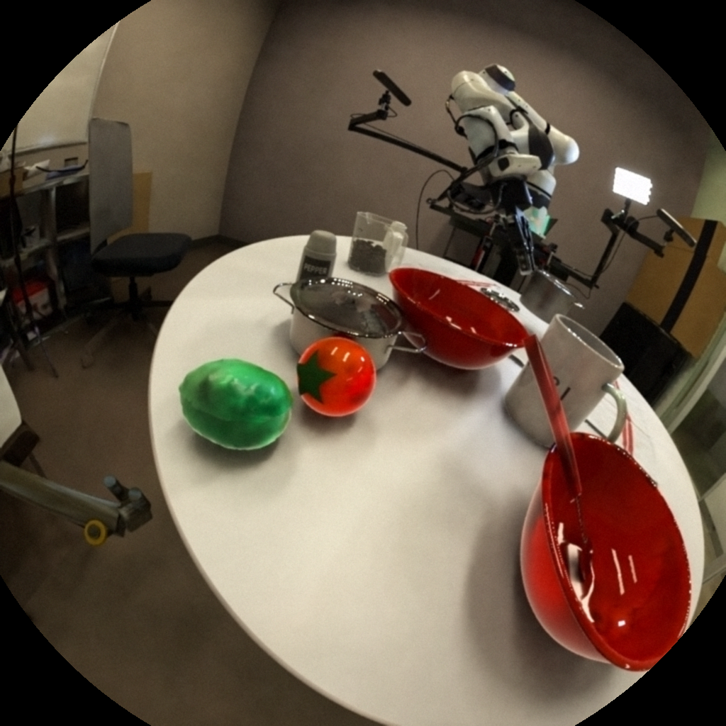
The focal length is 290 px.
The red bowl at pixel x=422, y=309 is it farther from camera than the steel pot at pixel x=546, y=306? no
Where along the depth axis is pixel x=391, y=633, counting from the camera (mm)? Depth: 87 mm.
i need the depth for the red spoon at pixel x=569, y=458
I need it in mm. The red spoon at pixel x=569, y=458 sits about 123 mm away.
